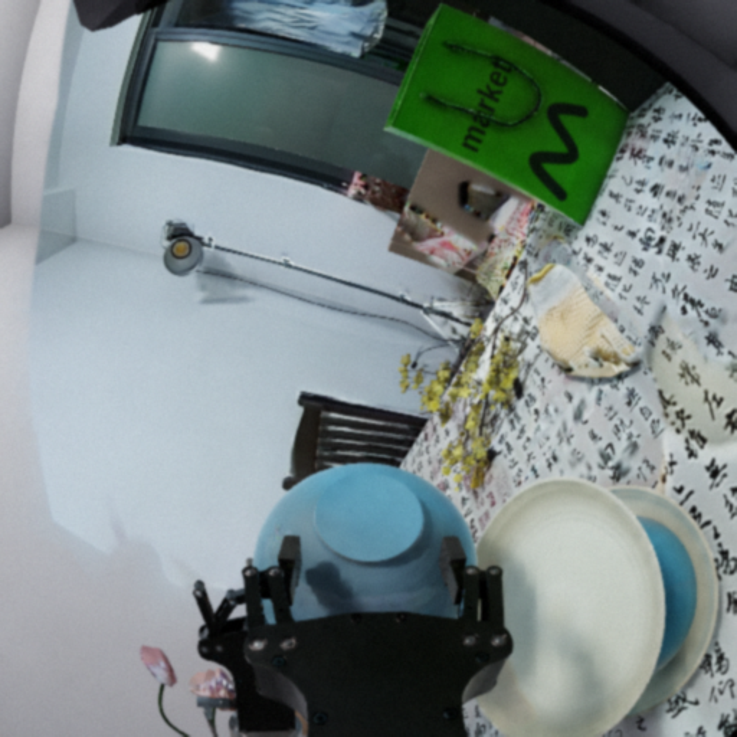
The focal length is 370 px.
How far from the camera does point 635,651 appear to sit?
12.5cm

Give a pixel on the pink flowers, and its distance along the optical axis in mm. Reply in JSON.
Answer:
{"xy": [157, 657], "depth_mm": 358}

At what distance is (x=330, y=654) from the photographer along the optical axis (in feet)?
0.301

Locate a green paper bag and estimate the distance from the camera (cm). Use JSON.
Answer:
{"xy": [445, 89], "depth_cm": 31.3}

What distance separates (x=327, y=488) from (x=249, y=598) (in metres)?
0.087

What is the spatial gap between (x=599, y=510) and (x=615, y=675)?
113mm

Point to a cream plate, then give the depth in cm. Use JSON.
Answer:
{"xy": [695, 549], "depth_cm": 16.4}

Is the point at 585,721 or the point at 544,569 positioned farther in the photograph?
the point at 544,569

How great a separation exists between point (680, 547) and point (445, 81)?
479 mm

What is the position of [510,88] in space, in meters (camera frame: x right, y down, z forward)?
(0.159, -0.314, 0.307)

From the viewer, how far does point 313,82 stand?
4.579 ft

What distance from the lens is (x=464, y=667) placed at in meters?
0.085

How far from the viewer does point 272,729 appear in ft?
0.560

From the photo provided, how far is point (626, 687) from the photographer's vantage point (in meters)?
0.114

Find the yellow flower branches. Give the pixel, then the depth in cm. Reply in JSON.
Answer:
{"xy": [465, 379], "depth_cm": 48.5}

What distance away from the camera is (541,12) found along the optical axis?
0.230m

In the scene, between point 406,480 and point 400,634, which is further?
point 406,480

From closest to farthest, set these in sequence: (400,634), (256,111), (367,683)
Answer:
(367,683) < (400,634) < (256,111)

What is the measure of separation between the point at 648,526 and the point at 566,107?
441mm

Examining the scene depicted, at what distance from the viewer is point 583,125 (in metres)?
0.323

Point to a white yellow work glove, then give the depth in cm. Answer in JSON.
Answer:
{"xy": [573, 315], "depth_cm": 36.4}

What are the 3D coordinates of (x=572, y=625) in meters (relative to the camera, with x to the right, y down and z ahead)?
(0.139, 0.175, 0.180)
